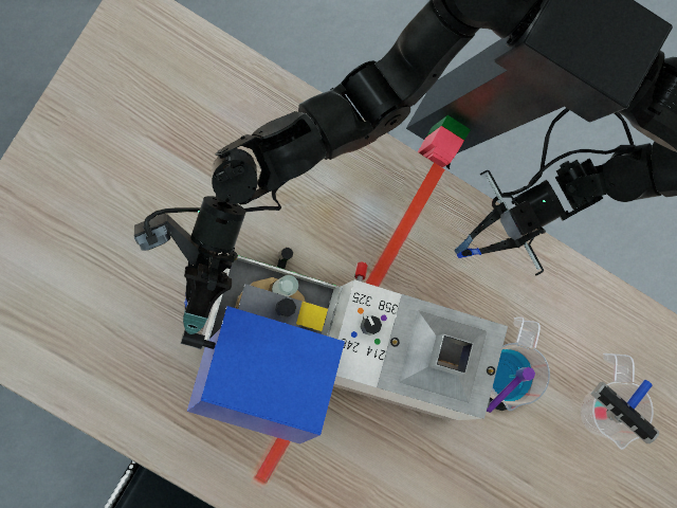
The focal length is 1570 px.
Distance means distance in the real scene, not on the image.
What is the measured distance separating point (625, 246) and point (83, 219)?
4.426ft

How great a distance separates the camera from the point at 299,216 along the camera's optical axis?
7.655 feet

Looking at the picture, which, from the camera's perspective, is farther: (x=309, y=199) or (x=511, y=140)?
(x=511, y=140)

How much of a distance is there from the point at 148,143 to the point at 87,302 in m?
0.249

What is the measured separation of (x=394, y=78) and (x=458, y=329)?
0.377 metres

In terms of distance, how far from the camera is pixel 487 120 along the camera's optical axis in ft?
7.614

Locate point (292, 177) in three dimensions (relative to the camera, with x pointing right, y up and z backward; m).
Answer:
(-0.058, 0.097, -1.979)

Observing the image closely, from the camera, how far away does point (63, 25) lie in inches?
119.59

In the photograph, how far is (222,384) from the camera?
2.039m

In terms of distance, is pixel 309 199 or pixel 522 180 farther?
pixel 522 180

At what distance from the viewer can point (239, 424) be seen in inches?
84.71

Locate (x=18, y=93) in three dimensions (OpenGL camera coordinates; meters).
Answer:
(-0.611, 0.306, -3.004)

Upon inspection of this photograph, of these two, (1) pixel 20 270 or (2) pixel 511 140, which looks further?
(2) pixel 511 140

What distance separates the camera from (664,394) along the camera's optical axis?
95.14 inches

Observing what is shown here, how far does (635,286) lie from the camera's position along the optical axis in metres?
3.213

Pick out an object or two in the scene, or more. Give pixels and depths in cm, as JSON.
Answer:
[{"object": "chimney", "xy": [419, 320], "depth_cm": 216.9}, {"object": "sooty burner", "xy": [627, 415], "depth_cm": 228.3}, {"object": "spectrometer", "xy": [263, 345], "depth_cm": 206.2}]

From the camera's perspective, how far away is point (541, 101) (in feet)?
6.866

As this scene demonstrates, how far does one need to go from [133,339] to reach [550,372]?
2.068 feet
